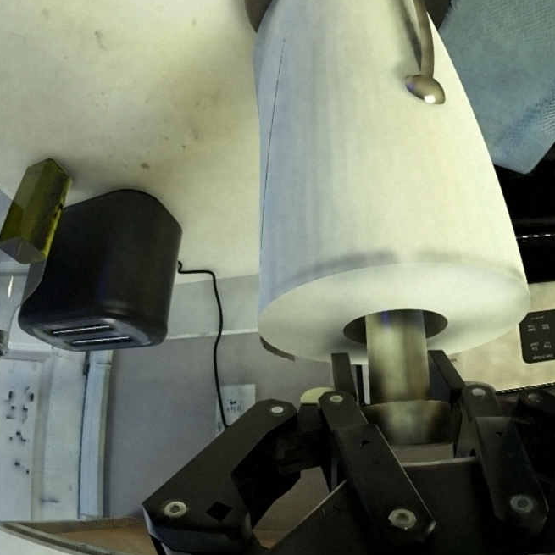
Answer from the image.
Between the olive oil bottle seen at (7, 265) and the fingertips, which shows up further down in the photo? the fingertips
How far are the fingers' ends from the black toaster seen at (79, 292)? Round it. 0.43 meters
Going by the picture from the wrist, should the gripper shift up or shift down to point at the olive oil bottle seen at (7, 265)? up
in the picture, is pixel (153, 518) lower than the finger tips yes
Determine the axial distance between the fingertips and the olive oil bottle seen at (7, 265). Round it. 0.20 meters
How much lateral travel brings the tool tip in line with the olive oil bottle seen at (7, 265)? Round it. 0.38 meters to the left
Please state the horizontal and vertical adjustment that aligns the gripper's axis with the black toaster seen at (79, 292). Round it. 0.33 meters to the left, 0.04 meters down
